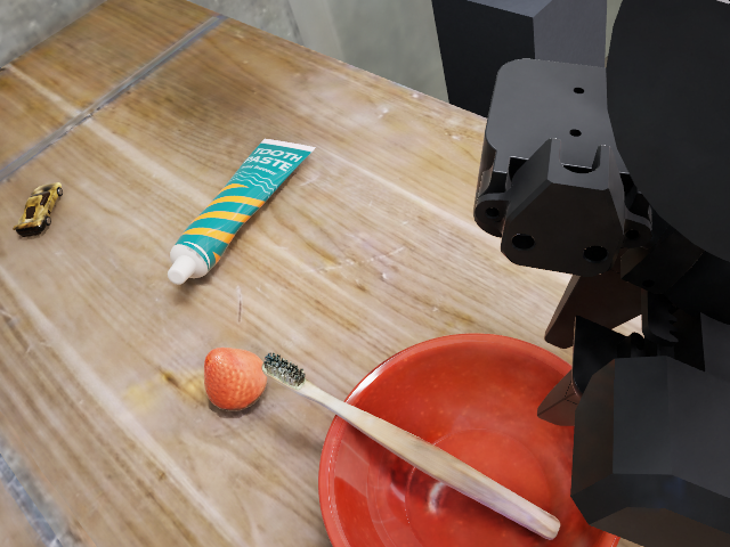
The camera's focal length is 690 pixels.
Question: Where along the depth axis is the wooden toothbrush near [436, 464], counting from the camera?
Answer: 38.3 centimeters.

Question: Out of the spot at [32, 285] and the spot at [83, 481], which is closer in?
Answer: The spot at [83, 481].

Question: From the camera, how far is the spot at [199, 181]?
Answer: 65.8 centimeters.

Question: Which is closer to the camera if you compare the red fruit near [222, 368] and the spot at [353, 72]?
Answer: The red fruit near [222, 368].

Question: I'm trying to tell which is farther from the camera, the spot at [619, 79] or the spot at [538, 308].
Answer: The spot at [538, 308].

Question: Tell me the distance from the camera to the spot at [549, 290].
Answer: 48.7 centimeters.

